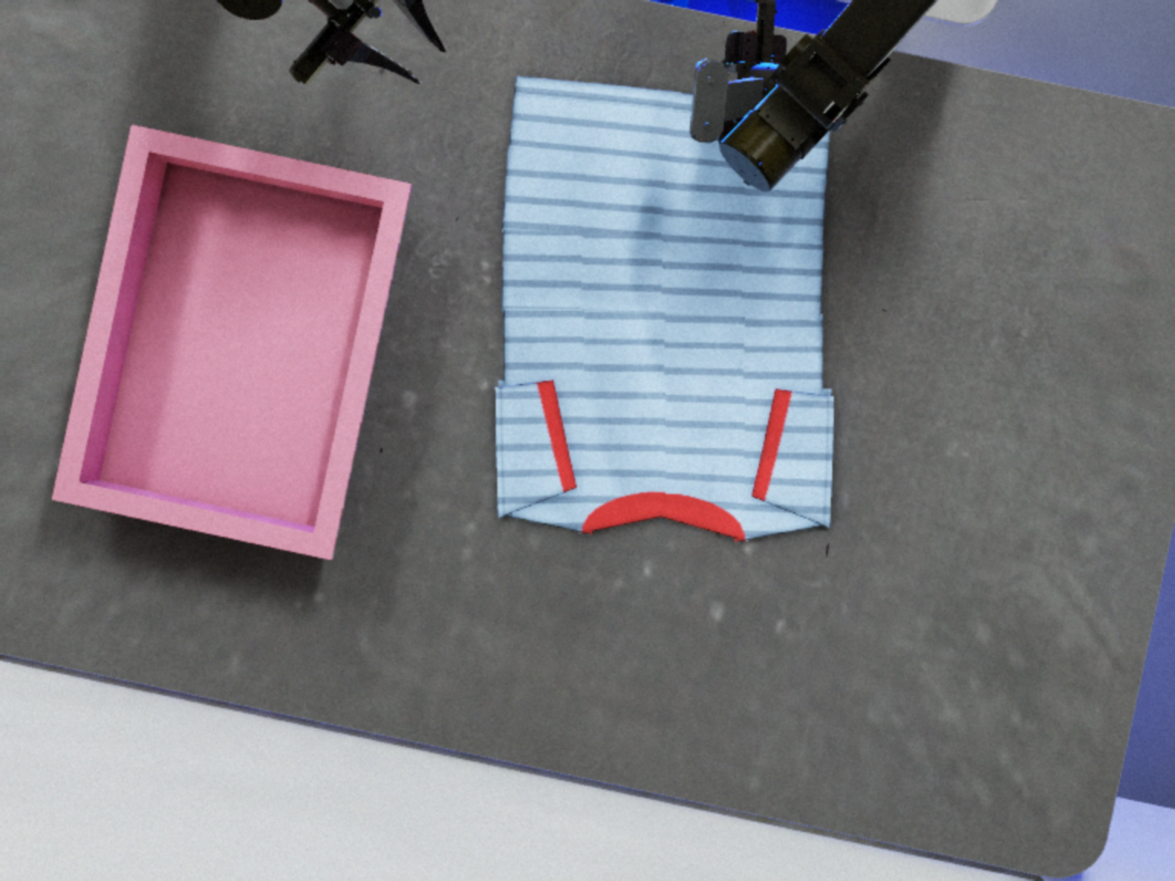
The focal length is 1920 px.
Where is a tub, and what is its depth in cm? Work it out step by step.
Position in the image: (236, 239)
Edges: (192, 530), (271, 154)
Span in pixels = sqrt((271 - 192)^2 + (530 - 154)^2) = 384 px
True span ≈ 36.9 cm
Depth = focal length * true span / span in pixels = 1920 * 36.9 / 384 = 184.5 cm
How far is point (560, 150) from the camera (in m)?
1.912
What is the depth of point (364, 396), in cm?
184.5
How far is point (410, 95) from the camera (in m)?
1.921
